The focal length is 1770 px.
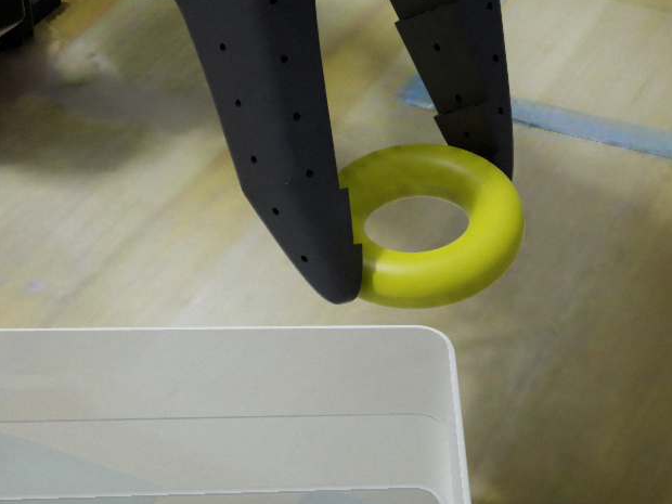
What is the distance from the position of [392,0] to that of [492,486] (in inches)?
4.43

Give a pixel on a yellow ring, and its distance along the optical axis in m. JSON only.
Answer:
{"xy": [495, 235], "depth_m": 0.318}

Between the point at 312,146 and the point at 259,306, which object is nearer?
the point at 312,146

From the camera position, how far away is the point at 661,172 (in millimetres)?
474

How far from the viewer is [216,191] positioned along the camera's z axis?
470 mm

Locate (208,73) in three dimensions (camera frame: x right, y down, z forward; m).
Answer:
(-0.022, -0.031, 0.308)

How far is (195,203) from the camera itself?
0.466 m

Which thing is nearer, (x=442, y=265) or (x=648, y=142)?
(x=442, y=265)

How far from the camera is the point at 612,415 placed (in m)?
0.405

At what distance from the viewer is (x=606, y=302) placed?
43.4 cm

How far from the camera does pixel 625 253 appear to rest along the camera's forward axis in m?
0.449

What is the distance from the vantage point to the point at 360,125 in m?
0.492

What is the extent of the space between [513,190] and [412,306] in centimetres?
3.1

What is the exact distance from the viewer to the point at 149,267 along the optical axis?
17.56 inches

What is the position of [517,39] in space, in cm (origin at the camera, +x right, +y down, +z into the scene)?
(5.4, -6.3, 52.4)

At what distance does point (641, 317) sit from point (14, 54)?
20.5 centimetres

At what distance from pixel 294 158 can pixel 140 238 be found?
15.9 centimetres

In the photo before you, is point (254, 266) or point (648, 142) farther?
point (648, 142)
